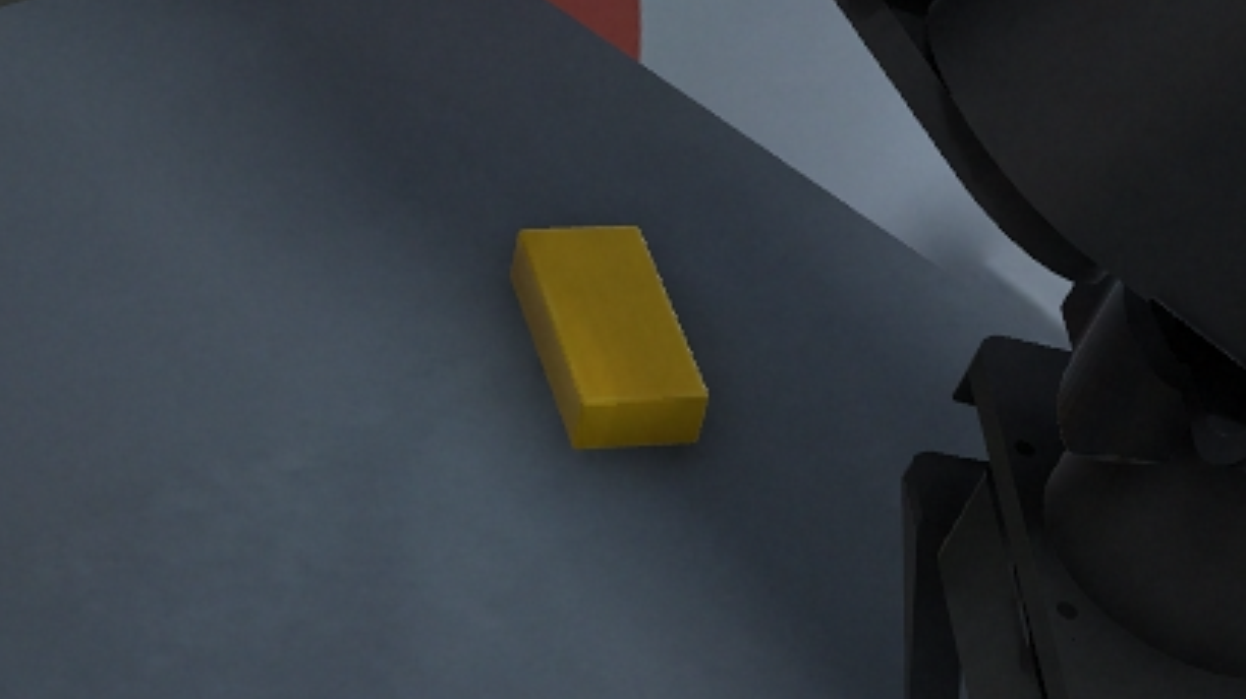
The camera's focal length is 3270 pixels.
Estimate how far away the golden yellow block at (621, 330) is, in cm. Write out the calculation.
Actual size ≈ 3.3 cm
Opposite edges: (540, 360), (674, 311)
Apparent size = √((674 - 540)² + (360 - 311)²) = 143 px
Depth = focal length × actual size / apparent size = 3270 × 3.3 / 143 = 75.5 cm
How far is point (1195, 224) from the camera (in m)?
0.482
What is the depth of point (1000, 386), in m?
0.589
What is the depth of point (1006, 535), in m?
0.567
